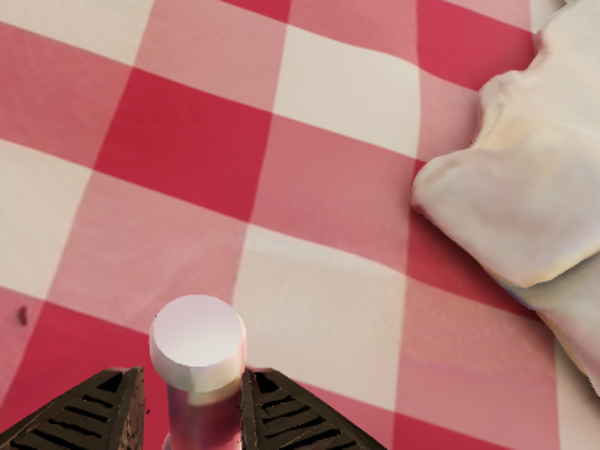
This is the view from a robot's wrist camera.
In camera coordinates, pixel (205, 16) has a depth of 0.310 m.
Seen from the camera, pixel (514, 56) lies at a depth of 0.346 m.
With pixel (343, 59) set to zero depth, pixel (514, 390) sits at -0.062 m.
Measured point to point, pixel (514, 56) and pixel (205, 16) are 0.113 m apart.
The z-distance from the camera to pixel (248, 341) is 0.239 m.
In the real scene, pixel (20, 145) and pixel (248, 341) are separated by 0.082 m, point to point.
